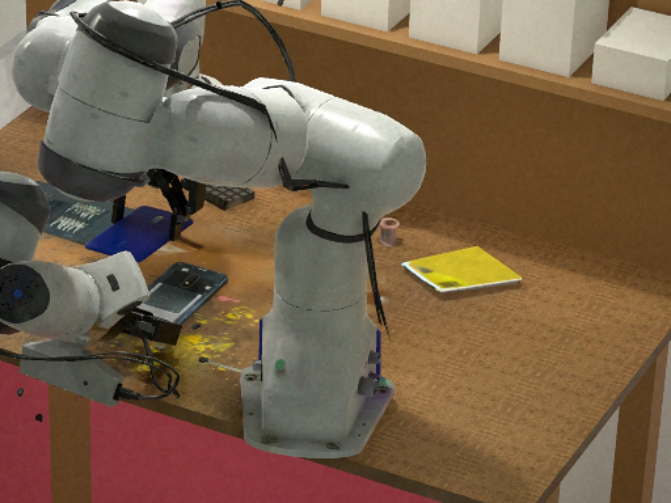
Input: So how far away from us is the flat yellow square at pixel (469, 275) in this picture in m?
Output: 3.53 meters
Input: Give the depth of the phone back cover at pixel (136, 225) relative to the camera. (in m)
Output: 3.47 meters
Input: the depth at pixel (232, 109) in m?
Output: 2.89 meters
Input: Give me the range from the camera to pixel (573, 64). (in m)
Output: 3.37 meters
